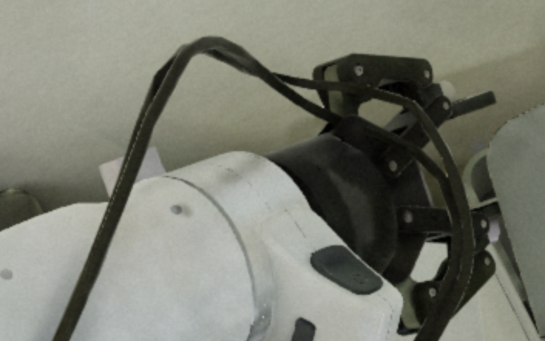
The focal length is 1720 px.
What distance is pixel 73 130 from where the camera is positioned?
138.9 cm

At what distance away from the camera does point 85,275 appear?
2.030ft

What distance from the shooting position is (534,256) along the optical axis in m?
0.875

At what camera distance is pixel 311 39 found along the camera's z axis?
4.498ft

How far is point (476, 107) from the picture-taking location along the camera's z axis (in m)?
0.869

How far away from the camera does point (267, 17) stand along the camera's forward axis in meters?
1.335

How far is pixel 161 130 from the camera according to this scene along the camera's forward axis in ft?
4.656

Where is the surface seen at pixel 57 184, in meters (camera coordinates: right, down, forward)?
(-0.180, 0.012, 1.444)

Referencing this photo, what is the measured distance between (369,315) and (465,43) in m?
0.758

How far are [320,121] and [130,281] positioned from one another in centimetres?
81.1

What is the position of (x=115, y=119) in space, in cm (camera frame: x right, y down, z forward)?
(-12.7, -4.1, 139.2)

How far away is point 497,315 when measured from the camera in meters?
1.009

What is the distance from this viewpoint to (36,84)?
133.0 centimetres

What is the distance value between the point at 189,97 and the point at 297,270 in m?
0.697

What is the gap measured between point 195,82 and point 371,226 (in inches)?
24.76

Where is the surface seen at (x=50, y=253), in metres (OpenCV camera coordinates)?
(-0.085, 0.032, 0.657)
